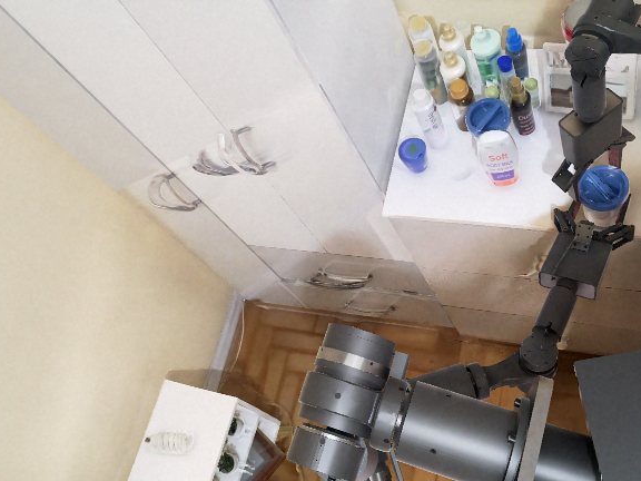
(1) How far does the spot at (107, 435) lie from the point of view of this shot? Give it in m. Round it. Answer in a sentence.
Solution: Judging by eye, the spot at (107, 435) is 2.1 m from the camera.
(2) How much distance lies between the wardrobe drawer located at (427, 303) and the wardrobe door located at (234, 190), point to point? Give it in m. Round it. Answer in a sentence.
Solution: A straight line from the wardrobe drawer located at (427, 303) to the wardrobe door located at (234, 190) would be 0.7 m long.
(3) Could you estimate how far the spot at (215, 241) is from the camera? Give it in m. Round it. Answer in a sentence.
Solution: The range from the camera to the spot at (215, 241) is 2.1 m.
(4) How far away from the viewer does the wardrobe door located at (234, 190) sit? Give it in m. Round it. Answer in a sentence.
Solution: Relative to the camera, the wardrobe door located at (234, 190) sits at a depth of 1.8 m.
(5) Tell me the distance from the viewpoint to the wardrobe drawer located at (427, 303). Give it in m. Round it. Answer in a sentence.
Solution: The wardrobe drawer located at (427, 303) appears at a camera distance of 2.1 m.
(6) closer one? the white lotion bottle located at (506, 156) / the spot at (601, 22)
Answer in a sentence.
Solution: Between the white lotion bottle located at (506, 156) and the spot at (601, 22), the one that comes first in depth is the spot at (601, 22).
(7) Tell me the distance between the camera and the spot at (166, 184). Give it in m. Round it. Answer in a sentence.
Solution: The spot at (166, 184) has a depth from the camera of 1.8 m.
